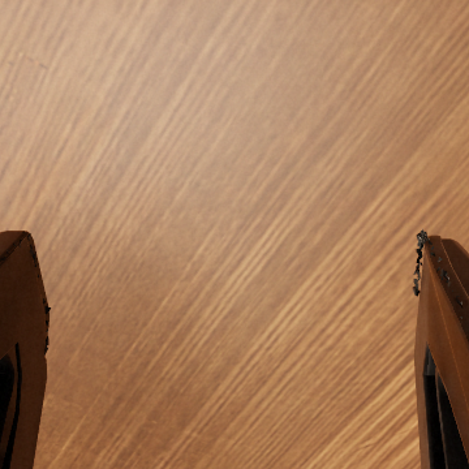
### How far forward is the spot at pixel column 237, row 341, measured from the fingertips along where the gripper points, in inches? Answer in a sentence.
Moving straight along its axis, the tool tip reaches the level of the spot at pixel column 237, row 341 after 5.5 in.

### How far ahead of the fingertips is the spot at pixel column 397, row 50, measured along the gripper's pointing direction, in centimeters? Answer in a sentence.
Ignoring sideways offset, the spot at pixel column 397, row 50 is ahead of the fingertips along the gripper's pointing direction by 13.8 cm.

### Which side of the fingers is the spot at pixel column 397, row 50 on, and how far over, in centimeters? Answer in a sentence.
The left/right gap between the gripper fingers and the spot at pixel column 397, row 50 measures 3.1 cm to the right.

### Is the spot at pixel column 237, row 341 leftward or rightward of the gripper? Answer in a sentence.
The side of the gripper that the spot at pixel column 237, row 341 is on is the left.

